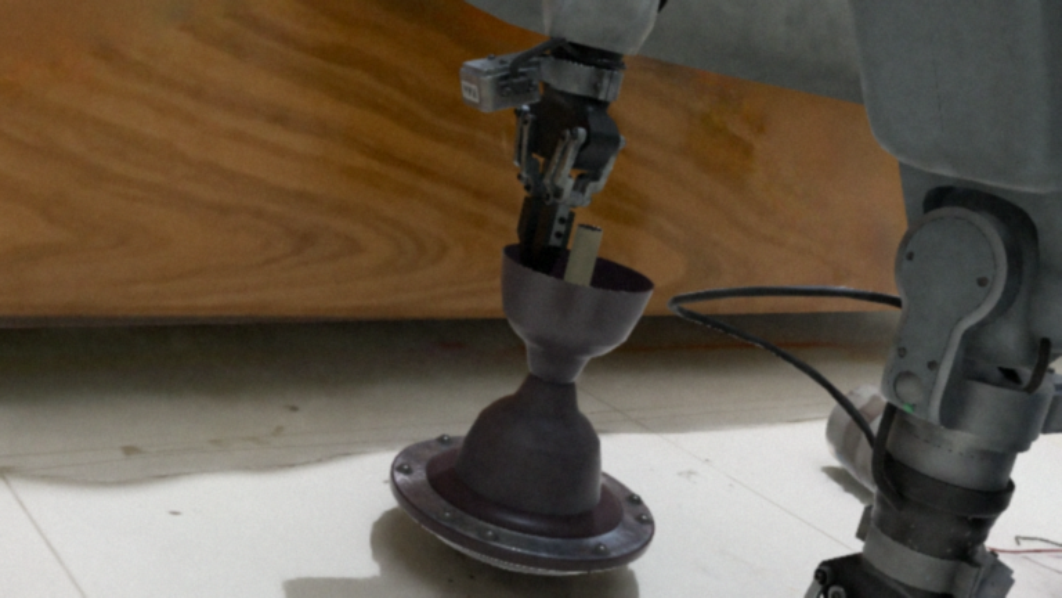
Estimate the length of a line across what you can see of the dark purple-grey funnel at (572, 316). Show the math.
Actual size ≈ 9.2 cm
Edges: (503, 309), (636, 324)
Size in the image = √((636 − 503)² + (324 − 309)²) = 134 px
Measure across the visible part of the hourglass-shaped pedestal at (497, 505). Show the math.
Actual size ≈ 19.1 cm
Edges: (388, 478), (651, 544)
Size in the image = √((651 − 388)² + (544 − 478)²) = 271 px
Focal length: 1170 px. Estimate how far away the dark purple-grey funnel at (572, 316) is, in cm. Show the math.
Distance from the camera = focal length × actual size ÷ size in the image = 1170 × 9.2 ÷ 134 = 80.3 cm
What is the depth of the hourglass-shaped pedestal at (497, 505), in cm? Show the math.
Distance from the camera = focal length × actual size ÷ size in the image = 1170 × 19.1 ÷ 271 = 82.5 cm
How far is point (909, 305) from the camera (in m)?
0.57
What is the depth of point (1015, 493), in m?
1.29
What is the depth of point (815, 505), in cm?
111.0
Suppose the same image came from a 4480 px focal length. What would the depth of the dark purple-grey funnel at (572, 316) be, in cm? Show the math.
Distance from the camera = focal length × actual size ÷ size in the image = 4480 × 9.2 ÷ 134 = 307.6 cm
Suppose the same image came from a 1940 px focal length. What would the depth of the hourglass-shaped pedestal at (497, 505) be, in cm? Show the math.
Distance from the camera = focal length × actual size ÷ size in the image = 1940 × 19.1 ÷ 271 = 136.7 cm
